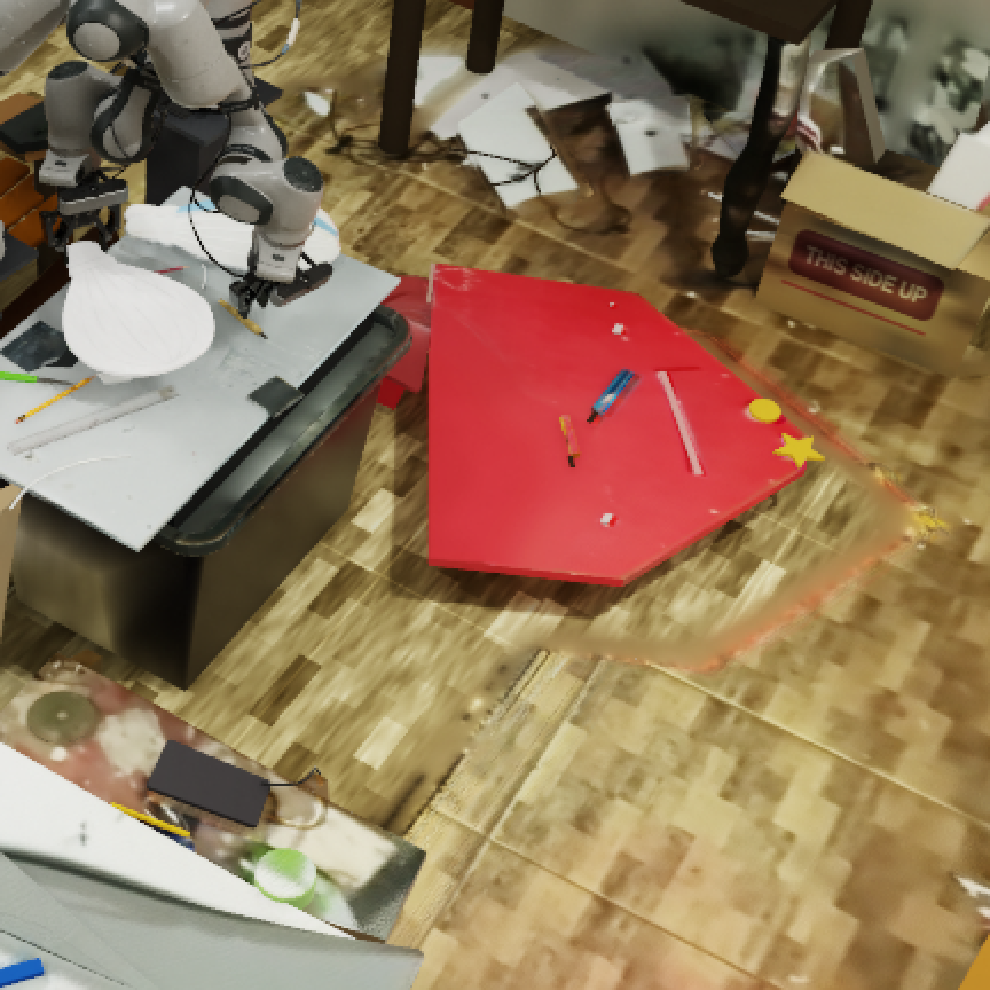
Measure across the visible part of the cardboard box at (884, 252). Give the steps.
True size ≈ 42.1 cm
Edges: (852, 338), (919, 160)
Apparent size = √((919 - 852)² + (338 - 160)²) = 190 px
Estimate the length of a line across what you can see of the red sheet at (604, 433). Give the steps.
True size ≈ 66.9 cm
Edges: (429, 413), (771, 452)
Apparent size = √((771 - 429)² + (452 - 413)²) = 344 px
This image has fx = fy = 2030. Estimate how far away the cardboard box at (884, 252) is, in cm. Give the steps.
Distance = focal length · true size / apparent size = 2030 · 42.1 / 190 = 449.8 cm
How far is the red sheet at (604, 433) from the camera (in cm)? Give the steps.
Distance = focal length · true size / apparent size = 2030 · 66.9 / 344 = 394.8 cm
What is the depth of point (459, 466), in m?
3.84
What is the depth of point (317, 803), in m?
2.86
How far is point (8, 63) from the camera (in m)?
3.08
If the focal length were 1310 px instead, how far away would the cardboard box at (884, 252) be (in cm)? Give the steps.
Distance = focal length · true size / apparent size = 1310 · 42.1 / 190 = 290.3 cm
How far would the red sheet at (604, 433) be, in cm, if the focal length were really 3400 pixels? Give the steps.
Distance = focal length · true size / apparent size = 3400 · 66.9 / 344 = 661.2 cm
